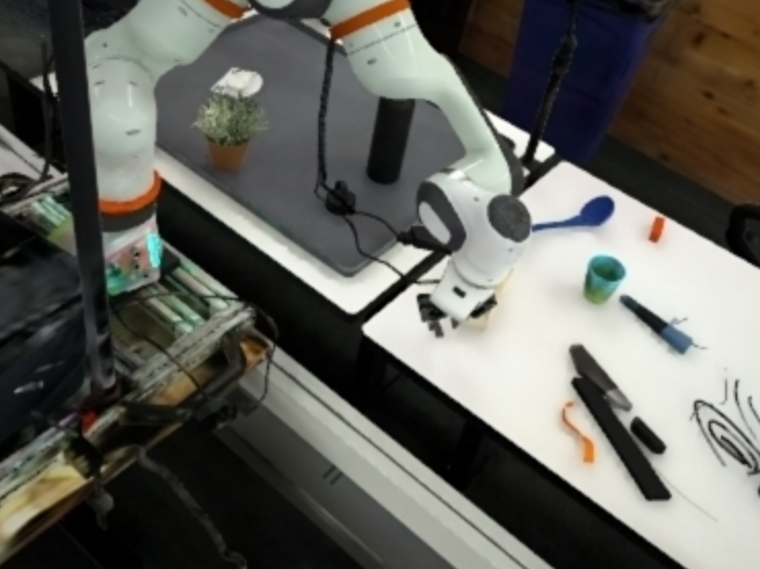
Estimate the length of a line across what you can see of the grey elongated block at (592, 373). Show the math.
Actual span: about 14.3 cm
Edge pixels: (570, 347), (624, 410)
Span in pixels = sqrt((624 - 570)^2 + (410 - 347)^2) = 83 px
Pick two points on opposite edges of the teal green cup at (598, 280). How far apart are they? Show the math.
Actual span: about 9.7 cm
Edge pixels: (585, 299), (614, 258)
Span in pixels = sqrt((614 - 585)^2 + (299 - 258)^2) = 50 px
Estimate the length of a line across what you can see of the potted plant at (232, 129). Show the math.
Actual span: about 10.6 cm
Edge pixels: (205, 110), (250, 142)
Span in pixels = sqrt((250 - 205)^2 + (142 - 110)^2) = 55 px
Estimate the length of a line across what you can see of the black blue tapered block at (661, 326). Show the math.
Actual span: about 14.9 cm
Edge pixels: (625, 296), (687, 347)
Span in pixels = sqrt((687 - 625)^2 + (347 - 296)^2) = 80 px
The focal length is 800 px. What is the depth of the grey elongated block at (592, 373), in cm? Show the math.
Distance from the camera = focal length * actual span / span in pixels = 800 * 14.3 / 83 = 137.8 cm
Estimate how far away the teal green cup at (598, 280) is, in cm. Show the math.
Distance from the camera = focal length * actual span / span in pixels = 800 * 9.7 / 50 = 155.2 cm
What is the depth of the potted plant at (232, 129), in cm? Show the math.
Distance from the camera = focal length * actual span / span in pixels = 800 * 10.6 / 55 = 154.2 cm
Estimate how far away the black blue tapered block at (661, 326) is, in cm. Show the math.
Distance from the camera = focal length * actual span / span in pixels = 800 * 14.9 / 80 = 149.0 cm
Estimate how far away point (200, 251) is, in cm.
248.5
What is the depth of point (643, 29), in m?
2.816
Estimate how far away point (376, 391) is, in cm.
217.1
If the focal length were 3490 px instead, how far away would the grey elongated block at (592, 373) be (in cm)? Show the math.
Distance from the camera = focal length * actual span / span in pixels = 3490 * 14.3 / 83 = 601.3 cm
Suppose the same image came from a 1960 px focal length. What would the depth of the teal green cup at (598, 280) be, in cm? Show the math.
Distance from the camera = focal length * actual span / span in pixels = 1960 * 9.7 / 50 = 380.2 cm
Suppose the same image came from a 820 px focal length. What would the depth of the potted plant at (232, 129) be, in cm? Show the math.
Distance from the camera = focal length * actual span / span in pixels = 820 * 10.6 / 55 = 158.0 cm
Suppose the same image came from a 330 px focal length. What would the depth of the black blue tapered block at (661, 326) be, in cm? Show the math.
Distance from the camera = focal length * actual span / span in pixels = 330 * 14.9 / 80 = 61.5 cm
